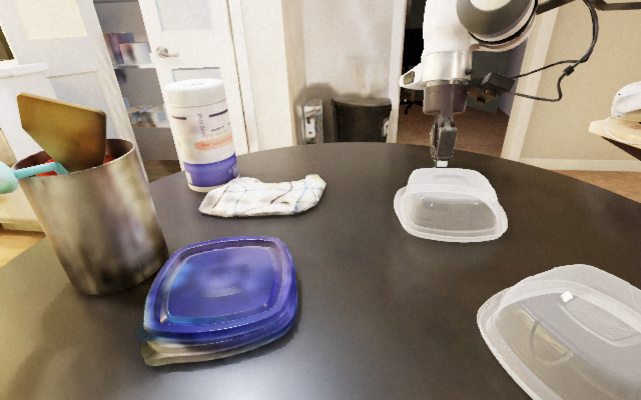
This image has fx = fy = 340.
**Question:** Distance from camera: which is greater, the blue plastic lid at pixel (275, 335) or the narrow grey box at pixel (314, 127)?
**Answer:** The narrow grey box.

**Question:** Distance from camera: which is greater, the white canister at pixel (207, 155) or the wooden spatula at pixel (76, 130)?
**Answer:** The white canister.

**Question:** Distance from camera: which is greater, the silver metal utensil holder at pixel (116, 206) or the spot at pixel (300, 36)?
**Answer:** The spot at pixel (300, 36).

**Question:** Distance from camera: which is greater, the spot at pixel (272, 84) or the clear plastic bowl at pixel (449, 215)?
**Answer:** The spot at pixel (272, 84).

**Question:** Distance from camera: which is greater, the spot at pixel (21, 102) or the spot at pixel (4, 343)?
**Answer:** The spot at pixel (4, 343).

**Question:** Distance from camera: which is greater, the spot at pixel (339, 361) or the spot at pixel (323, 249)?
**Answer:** The spot at pixel (323, 249).

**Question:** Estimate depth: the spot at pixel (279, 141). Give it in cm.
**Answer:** Roughly 213.9 cm.

